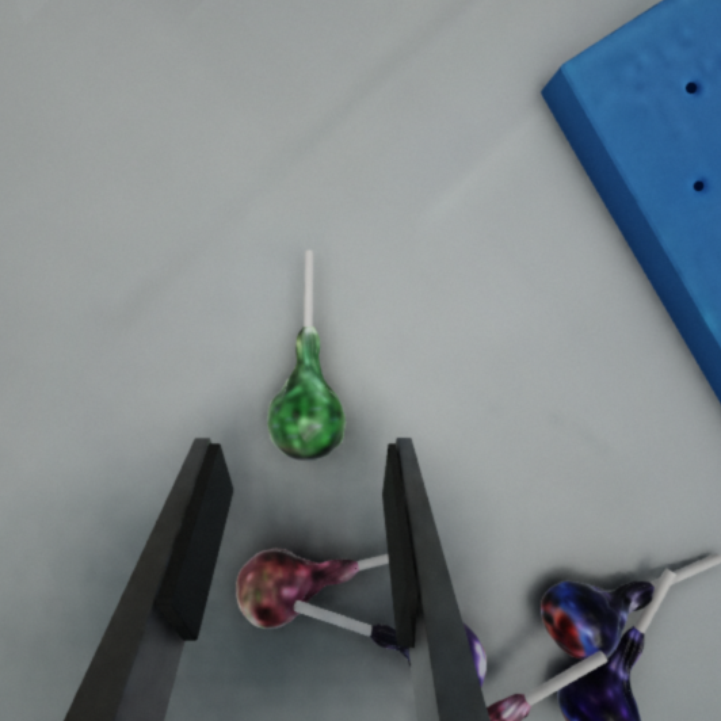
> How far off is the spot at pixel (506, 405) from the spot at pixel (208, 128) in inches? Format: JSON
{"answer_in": 6.4}
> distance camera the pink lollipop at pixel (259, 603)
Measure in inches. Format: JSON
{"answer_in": 5.1}
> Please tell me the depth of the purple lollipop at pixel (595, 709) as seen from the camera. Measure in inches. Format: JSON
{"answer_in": 5.7}
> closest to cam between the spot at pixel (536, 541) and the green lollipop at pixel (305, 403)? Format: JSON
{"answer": "green lollipop at pixel (305, 403)"}
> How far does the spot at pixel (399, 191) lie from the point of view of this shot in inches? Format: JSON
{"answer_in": 6.2}
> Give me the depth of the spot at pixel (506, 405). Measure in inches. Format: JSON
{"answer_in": 6.4}
